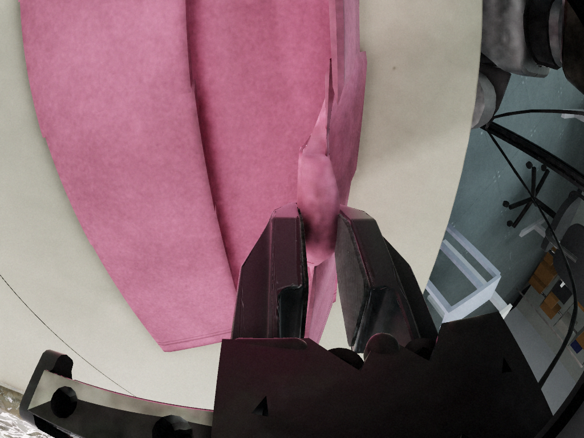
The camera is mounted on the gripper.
* **lens-to-pixel x=535, y=15 distance:** 16.7 centimeters
* **pixel x=259, y=128-to-pixel x=223, y=230 depth gap:** 3.0 centimeters
* **estimated depth of pixel x=347, y=247:** 7.6 centimeters
* **depth of pixel x=125, y=108:** 11.1 centimeters
* **pixel x=163, y=25-pixel x=401, y=421 closer to camera:** Pixel x=401, y=421
